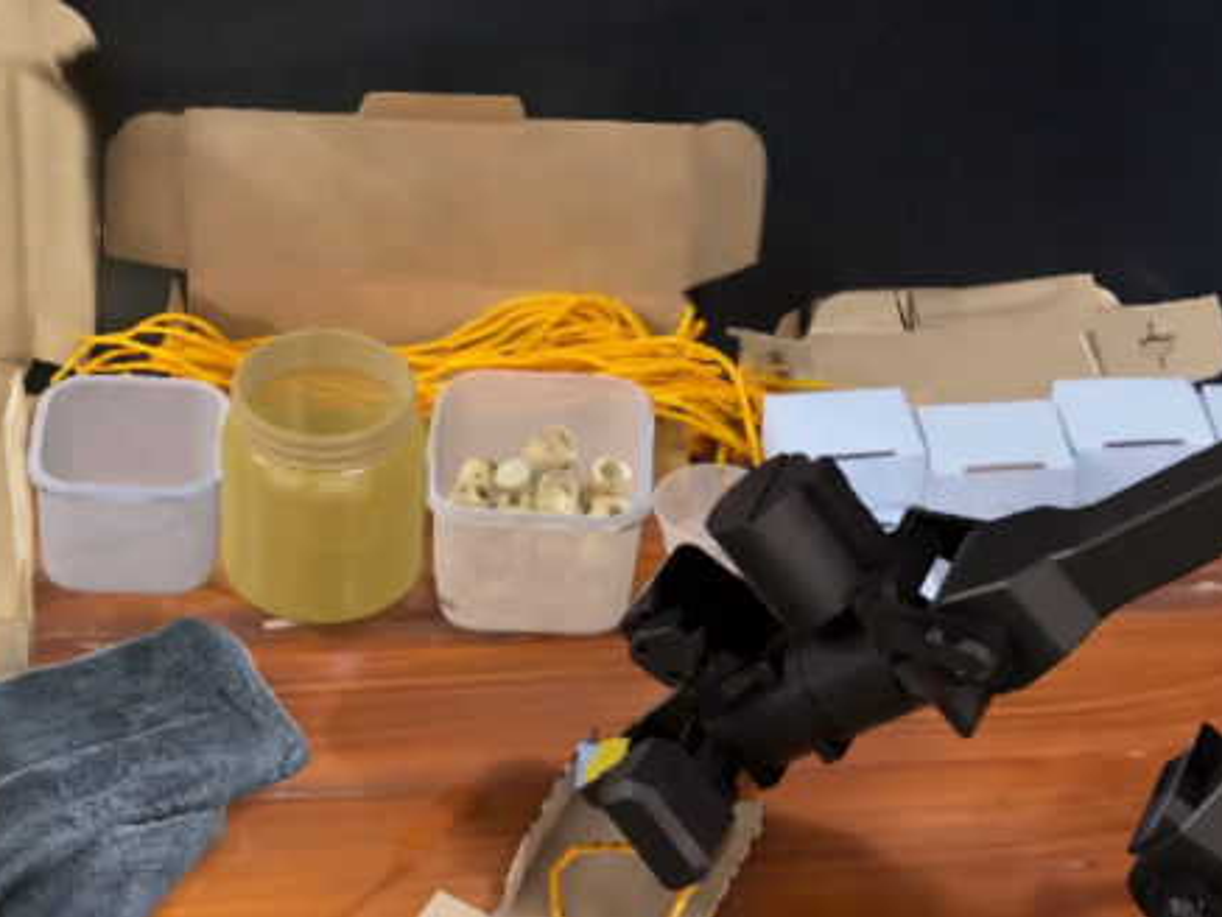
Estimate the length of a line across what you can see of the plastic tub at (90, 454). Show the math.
Real size ≈ 11.5 cm
Opposite edges: (119, 592), (133, 374)
Size in pixels = √((133 − 119)² + (592 − 374)²) = 218 px
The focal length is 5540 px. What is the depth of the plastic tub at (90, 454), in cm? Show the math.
Distance = focal length × real size ÷ size in pixels = 5540 × 11.5 ÷ 218 = 292.2 cm
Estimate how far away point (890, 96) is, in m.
2.978
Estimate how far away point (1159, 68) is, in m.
2.990
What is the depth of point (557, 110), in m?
2.968
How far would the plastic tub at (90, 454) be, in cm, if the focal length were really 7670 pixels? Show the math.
Distance = focal length × real size ÷ size in pixels = 7670 × 11.5 ÷ 218 = 404.6 cm
